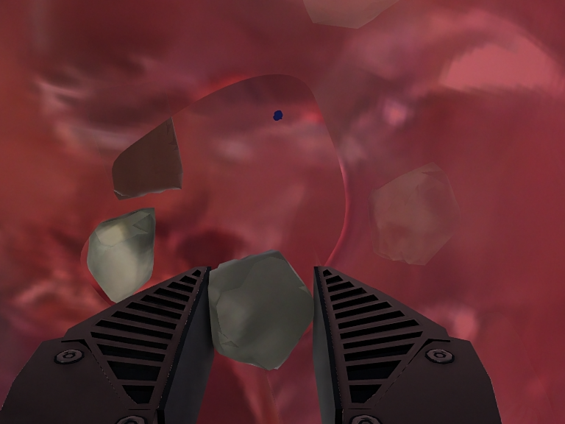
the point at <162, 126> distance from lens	6.5 inches
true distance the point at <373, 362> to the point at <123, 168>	3.7 inches
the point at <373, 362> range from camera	4.3 inches
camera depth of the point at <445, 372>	4.2 inches
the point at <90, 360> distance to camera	4.4 inches
